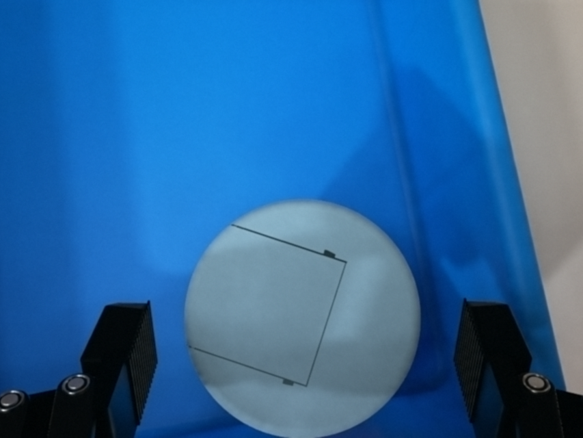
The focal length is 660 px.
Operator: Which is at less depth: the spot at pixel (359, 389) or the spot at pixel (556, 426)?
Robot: the spot at pixel (556, 426)
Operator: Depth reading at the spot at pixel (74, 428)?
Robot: 4.2 inches
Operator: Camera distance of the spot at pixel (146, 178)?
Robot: 8.8 inches
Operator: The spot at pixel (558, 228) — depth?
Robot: 8.7 inches
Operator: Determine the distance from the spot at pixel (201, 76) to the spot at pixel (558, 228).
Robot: 5.2 inches
